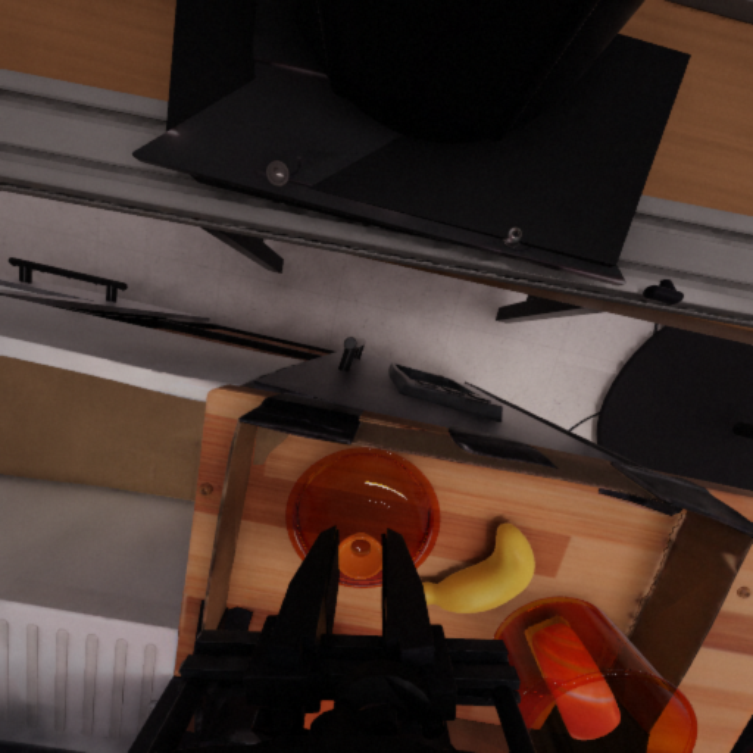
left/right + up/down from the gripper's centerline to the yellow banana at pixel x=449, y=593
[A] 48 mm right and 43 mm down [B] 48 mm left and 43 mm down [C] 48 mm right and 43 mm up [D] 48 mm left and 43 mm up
A

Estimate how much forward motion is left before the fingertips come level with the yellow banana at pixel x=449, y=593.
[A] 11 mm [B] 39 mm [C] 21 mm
A

